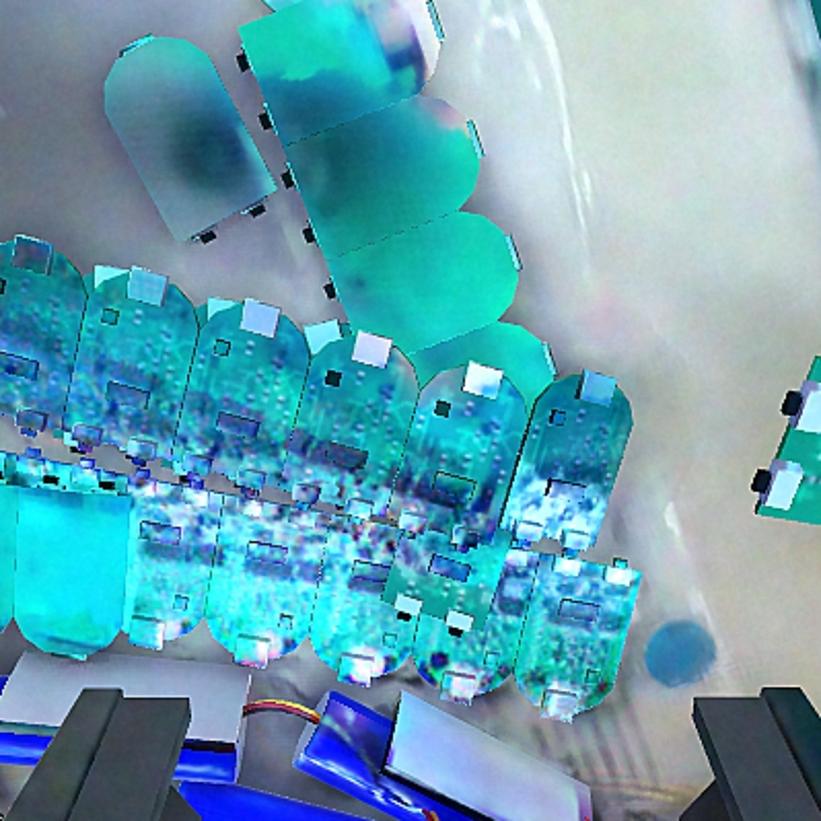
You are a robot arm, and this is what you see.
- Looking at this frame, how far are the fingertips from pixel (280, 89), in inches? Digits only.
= 5.9
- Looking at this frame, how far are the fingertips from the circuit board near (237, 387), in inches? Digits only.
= 5.0
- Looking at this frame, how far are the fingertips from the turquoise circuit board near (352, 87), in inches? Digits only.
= 5.8
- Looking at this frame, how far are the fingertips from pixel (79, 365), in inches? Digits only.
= 5.6
